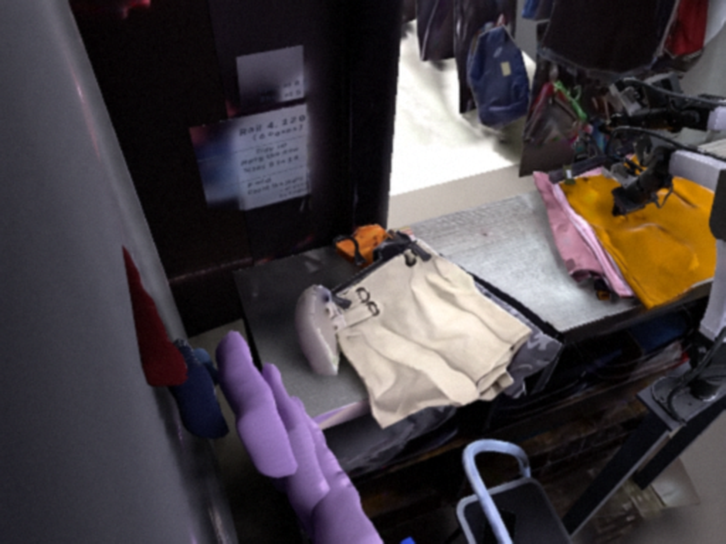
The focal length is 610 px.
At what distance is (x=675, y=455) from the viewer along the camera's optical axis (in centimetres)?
205.1

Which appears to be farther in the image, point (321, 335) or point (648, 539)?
point (648, 539)

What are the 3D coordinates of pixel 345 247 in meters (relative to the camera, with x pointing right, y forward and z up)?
(-0.043, 1.489, 0.061)

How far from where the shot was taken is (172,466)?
100.1 cm

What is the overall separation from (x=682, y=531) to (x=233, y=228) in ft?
6.581

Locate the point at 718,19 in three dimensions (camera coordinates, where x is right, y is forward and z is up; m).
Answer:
(1.441, 2.470, 1.027)

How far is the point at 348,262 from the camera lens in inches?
59.16

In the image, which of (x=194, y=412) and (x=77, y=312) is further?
(x=194, y=412)

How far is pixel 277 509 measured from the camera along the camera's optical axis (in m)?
2.232

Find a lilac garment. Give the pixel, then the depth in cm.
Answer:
[321,483], 103.4 cm

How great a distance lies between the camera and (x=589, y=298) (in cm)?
144.7

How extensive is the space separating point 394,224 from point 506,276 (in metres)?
1.736

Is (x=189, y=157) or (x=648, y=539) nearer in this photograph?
(x=189, y=157)

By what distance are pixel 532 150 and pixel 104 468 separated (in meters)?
2.932

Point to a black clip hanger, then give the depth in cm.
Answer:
(348, 284), 135.4 cm

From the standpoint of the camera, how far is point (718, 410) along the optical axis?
5.943 ft

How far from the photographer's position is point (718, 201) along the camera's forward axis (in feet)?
3.631

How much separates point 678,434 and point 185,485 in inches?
64.35

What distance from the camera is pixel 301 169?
1.402 m
